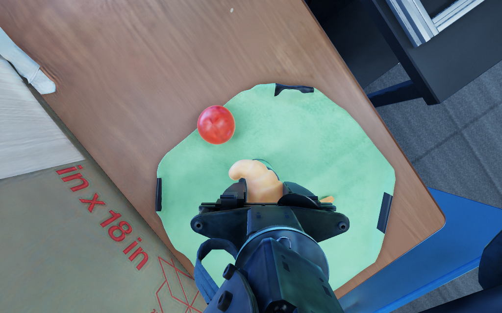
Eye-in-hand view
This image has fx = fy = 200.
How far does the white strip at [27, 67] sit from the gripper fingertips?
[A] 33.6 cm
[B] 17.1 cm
A
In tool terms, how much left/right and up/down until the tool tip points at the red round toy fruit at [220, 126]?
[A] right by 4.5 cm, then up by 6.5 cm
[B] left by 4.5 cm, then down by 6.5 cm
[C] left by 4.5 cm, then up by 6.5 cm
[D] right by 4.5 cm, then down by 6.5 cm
C
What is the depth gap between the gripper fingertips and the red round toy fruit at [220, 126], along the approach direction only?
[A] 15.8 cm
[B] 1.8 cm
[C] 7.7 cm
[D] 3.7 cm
D
